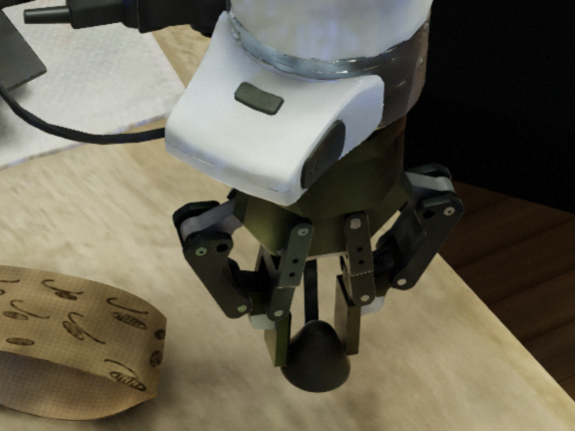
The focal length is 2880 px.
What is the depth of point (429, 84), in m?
2.628
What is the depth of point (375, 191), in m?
1.280
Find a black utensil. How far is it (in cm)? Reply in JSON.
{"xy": [310, 370], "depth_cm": 138.4}
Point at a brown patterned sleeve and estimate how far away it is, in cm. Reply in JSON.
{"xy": [101, 358], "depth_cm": 144.2}
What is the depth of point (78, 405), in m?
1.470
